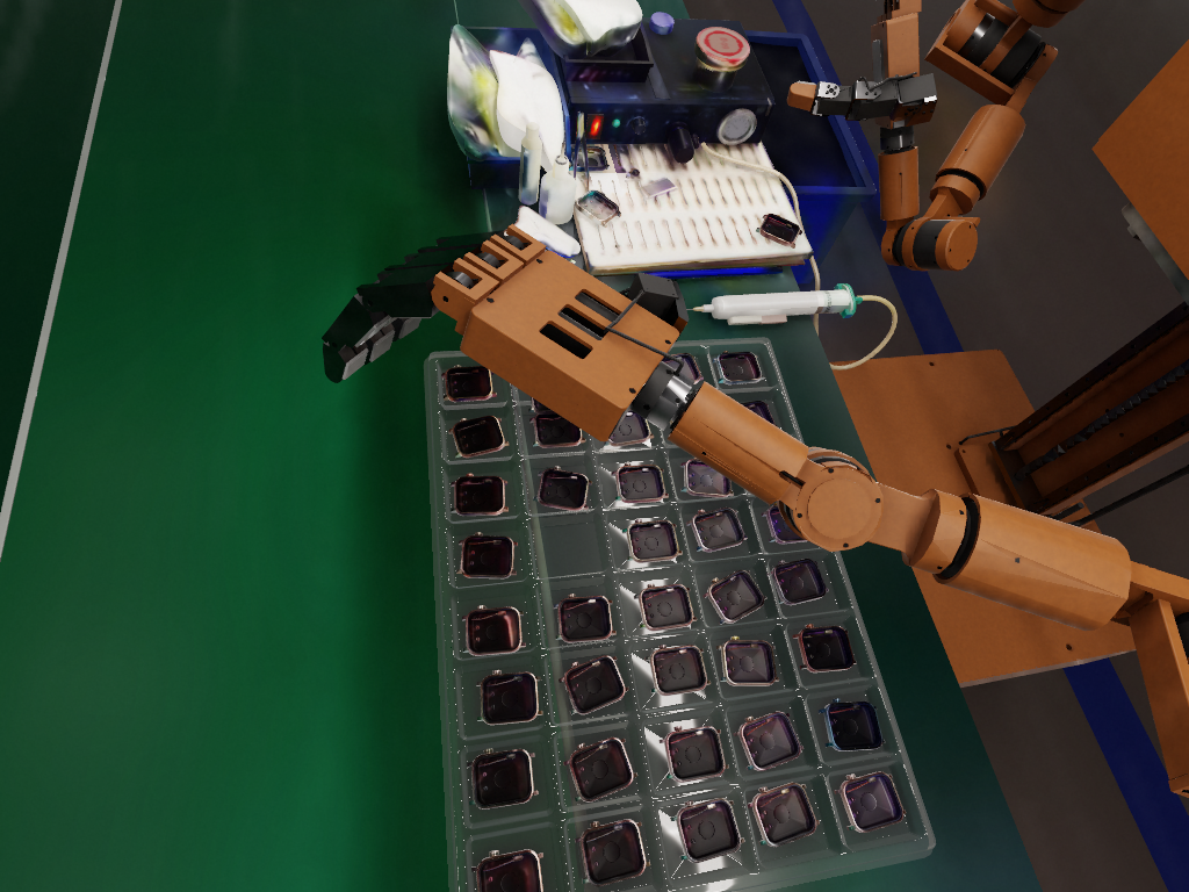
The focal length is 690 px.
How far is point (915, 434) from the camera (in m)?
1.225
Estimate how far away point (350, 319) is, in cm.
51.4
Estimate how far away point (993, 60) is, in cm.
95.1
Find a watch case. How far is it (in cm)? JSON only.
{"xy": [669, 681], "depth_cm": 56.7}
